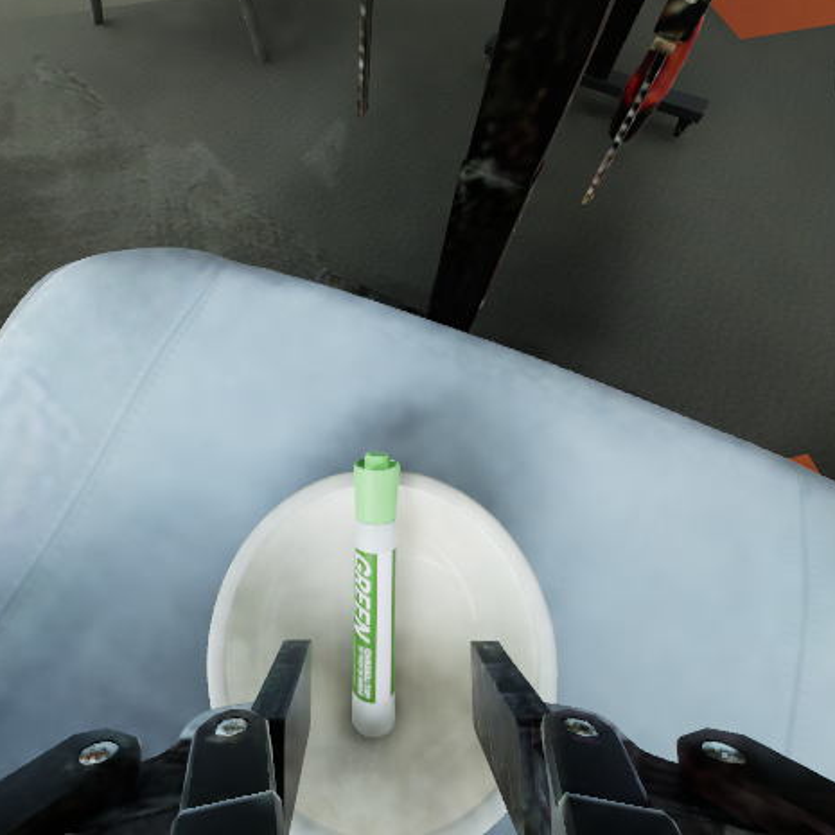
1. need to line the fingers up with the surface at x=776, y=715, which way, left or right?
right
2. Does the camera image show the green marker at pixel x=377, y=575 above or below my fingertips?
above
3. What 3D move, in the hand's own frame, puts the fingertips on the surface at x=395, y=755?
right by 0.6 centimetres / down by 6.7 centimetres / forward by 8.0 centimetres
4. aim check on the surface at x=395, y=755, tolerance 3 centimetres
nope
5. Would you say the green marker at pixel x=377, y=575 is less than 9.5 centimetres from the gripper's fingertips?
yep
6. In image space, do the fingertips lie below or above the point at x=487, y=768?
above
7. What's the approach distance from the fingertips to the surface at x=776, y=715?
8.4 centimetres
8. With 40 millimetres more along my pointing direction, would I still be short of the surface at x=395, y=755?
yep
